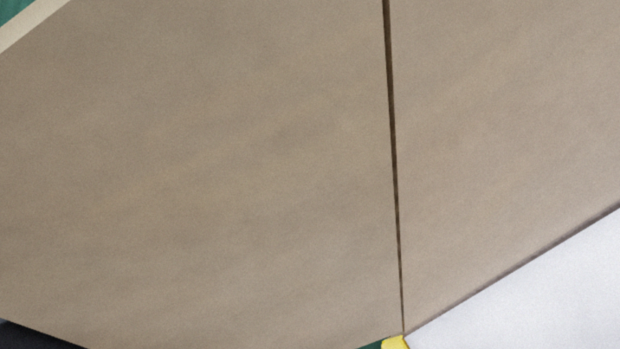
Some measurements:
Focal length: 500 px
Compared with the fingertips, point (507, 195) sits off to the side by 1 inch to the right.
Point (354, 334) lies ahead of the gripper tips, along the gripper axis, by 1 inch.
